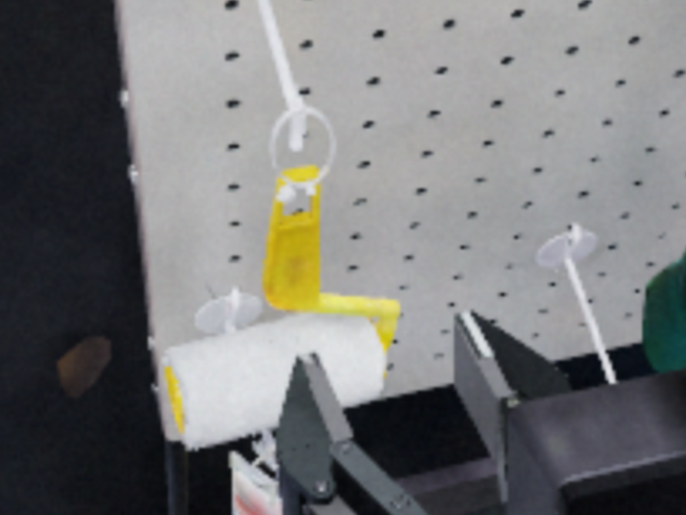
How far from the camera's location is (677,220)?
30.26 inches

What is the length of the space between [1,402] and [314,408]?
45.3cm

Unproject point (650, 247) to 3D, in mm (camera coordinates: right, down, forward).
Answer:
(166, -5, 787)

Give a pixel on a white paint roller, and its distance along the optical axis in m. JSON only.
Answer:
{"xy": [220, 382], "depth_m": 0.580}

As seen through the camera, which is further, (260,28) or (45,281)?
(45,281)

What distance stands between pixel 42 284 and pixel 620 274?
308 millimetres

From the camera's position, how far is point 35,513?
3.164 ft

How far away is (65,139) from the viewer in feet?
2.18

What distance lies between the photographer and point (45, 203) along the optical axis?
698 mm

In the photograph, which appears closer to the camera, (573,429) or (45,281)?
(573,429)

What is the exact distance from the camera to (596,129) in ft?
2.21

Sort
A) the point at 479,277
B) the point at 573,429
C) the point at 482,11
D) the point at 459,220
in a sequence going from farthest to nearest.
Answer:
the point at 479,277
the point at 459,220
the point at 482,11
the point at 573,429

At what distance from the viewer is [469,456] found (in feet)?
3.70

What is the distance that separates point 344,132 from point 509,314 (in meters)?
0.22

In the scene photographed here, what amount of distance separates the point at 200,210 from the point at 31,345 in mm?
191

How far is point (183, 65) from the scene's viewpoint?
56.5 cm

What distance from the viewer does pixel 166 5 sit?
53.5cm

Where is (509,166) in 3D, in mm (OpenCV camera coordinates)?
(77, -42, 681)
